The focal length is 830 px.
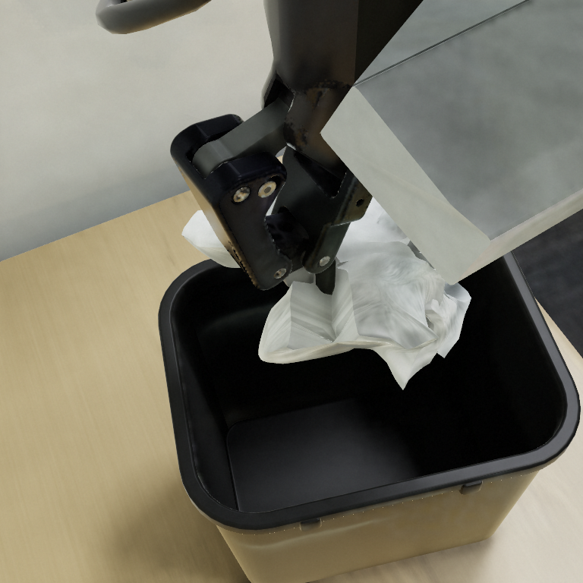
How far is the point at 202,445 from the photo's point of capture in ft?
1.42

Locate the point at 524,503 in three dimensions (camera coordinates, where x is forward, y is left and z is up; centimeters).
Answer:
(52.1, -14.7, -13.4)

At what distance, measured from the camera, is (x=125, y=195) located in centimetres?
68.7

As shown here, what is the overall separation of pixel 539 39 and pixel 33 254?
1.891ft

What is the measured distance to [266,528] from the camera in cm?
35.8

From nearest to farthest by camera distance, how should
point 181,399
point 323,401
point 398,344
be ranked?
point 398,344, point 181,399, point 323,401

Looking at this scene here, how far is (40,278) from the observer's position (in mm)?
644

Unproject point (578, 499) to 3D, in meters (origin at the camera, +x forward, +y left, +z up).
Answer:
(0.521, -0.181, -0.131)

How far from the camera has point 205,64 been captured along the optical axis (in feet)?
2.03

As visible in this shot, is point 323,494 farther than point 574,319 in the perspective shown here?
No

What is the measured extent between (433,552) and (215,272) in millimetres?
220

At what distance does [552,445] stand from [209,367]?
211 mm

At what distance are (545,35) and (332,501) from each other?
0.26 meters

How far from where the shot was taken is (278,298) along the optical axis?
0.47 metres

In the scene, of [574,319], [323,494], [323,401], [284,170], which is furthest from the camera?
[574,319]

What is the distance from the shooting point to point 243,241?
0.25 metres

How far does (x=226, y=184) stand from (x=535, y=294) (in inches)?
56.48

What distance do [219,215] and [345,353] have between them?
30.7cm

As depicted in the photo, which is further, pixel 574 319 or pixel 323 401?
pixel 574 319

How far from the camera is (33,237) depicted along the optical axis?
68.0cm

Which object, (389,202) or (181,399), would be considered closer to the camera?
(389,202)

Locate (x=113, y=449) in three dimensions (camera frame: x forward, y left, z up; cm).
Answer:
(55.7, 12.0, -10.7)

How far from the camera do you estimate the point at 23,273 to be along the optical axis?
0.65 m
